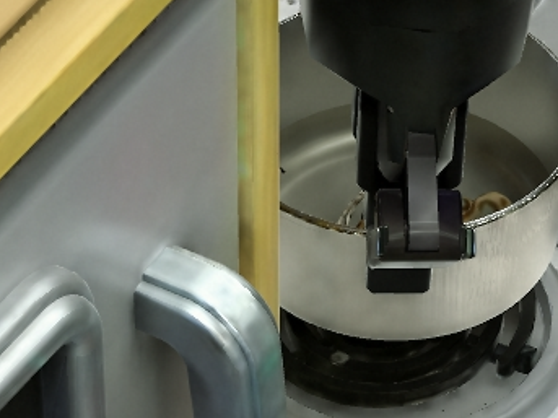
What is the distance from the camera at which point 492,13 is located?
1055 millimetres

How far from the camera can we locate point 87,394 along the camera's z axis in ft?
2.441

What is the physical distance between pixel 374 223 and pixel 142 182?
350 millimetres

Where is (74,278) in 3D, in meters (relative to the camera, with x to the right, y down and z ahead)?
(-0.043, 0.015, 0.730)

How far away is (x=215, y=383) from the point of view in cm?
77.7

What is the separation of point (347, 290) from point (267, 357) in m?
0.424

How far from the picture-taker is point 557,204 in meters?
1.216

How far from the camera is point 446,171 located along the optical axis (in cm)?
112.8

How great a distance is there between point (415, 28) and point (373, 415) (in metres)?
0.226

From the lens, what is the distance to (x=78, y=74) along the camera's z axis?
27.84 inches

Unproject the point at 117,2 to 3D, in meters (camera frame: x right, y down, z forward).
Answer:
(-0.033, -0.043, 0.716)

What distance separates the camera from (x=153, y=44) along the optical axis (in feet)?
2.418

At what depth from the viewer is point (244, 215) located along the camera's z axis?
2.672 ft

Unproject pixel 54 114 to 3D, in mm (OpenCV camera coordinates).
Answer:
(-45, -19, 704)

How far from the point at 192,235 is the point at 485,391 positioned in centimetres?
46.7

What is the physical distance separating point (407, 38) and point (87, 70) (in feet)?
1.152

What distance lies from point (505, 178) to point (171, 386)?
1.602ft

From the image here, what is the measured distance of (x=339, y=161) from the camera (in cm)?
129.2
